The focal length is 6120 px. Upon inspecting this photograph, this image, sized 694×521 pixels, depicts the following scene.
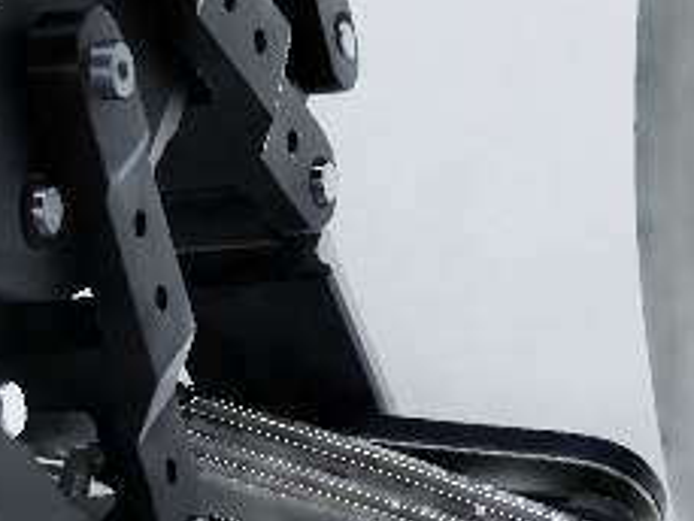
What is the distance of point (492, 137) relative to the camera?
30.77 inches

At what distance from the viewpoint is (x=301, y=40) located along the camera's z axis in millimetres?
703

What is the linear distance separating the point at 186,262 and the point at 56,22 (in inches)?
3.12

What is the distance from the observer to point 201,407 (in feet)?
2.288

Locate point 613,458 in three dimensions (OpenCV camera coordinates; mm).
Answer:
(31, 23, 705)

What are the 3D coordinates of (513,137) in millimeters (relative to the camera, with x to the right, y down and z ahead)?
(21, -16, 781)

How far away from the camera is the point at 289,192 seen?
69.1cm

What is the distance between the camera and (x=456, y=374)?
751mm

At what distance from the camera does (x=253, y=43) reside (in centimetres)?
67.2

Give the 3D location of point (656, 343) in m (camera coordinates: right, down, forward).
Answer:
(0.027, 0.007, 0.542)

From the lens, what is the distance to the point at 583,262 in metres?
0.762

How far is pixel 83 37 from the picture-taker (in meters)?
0.631

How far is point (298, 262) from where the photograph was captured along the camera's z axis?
2.306ft
